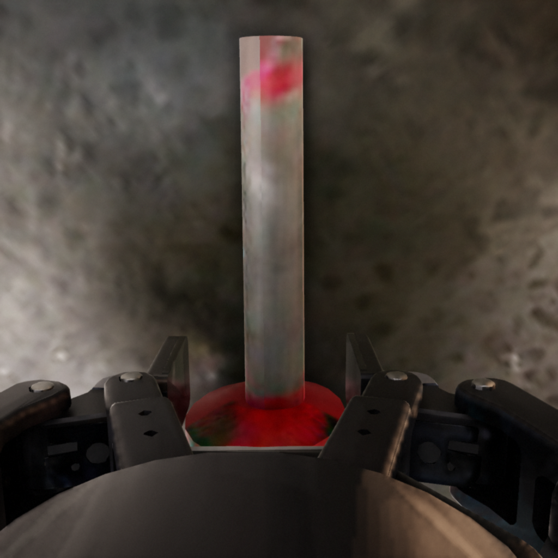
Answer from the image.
What is the distance that the fingertips are from the grey rod at (x=268, y=259)? (Unit: cm) No need to be exact.
3

What advance is still needed to bring the fingertips level with the surface at (x=270, y=71)? (Unit: cm) No need to be exact.
1

In gripper coordinates, how is the surface at (x=285, y=168) offset from the fingertips? (Unit: cm) No need to be exact. Use signs: + is left and up and forward.
-1, +6, +1

